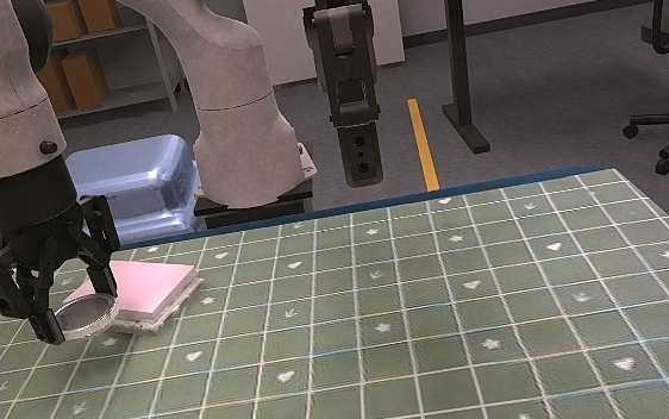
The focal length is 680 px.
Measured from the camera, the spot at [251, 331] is 688mm away.
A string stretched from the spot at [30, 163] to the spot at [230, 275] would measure 290mm.
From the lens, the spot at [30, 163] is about 562mm away.
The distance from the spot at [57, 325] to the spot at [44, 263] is 62mm.
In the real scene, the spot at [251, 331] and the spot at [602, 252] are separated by 374mm, point to point.
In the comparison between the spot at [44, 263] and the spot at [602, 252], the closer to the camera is the spot at [44, 263].
